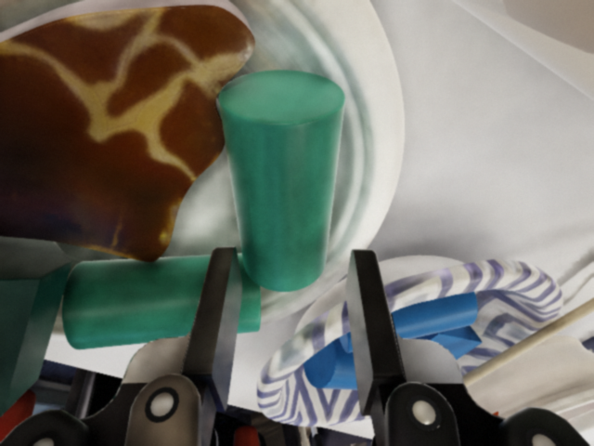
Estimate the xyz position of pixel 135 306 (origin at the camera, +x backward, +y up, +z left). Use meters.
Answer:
(-0.105, -0.026, 0.050)

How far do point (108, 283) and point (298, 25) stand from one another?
0.302ft

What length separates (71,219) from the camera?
0.093 metres

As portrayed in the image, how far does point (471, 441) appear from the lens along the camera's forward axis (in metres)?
0.060

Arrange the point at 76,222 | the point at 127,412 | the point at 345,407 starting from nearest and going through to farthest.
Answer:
the point at 127,412 < the point at 76,222 < the point at 345,407

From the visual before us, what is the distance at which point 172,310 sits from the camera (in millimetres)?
107

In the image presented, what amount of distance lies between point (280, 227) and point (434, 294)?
0.064m

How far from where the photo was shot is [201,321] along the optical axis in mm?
75

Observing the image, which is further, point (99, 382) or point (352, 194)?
point (99, 382)

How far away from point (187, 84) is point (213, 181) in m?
0.038

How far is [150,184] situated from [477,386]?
0.257 meters

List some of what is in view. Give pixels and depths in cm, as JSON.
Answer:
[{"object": "green cylinder", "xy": [284, 121], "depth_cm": 6.8}, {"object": "chopstick", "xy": [523, 347], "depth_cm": 15.6}]

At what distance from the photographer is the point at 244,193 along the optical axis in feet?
0.277

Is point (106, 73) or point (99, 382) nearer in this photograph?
point (106, 73)

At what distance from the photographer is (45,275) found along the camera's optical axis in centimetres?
8.5

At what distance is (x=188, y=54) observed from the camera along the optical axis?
0.228ft

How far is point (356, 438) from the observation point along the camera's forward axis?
141.9 centimetres

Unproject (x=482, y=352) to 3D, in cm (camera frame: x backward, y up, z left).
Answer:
(-19.7, -7.6, -10.9)
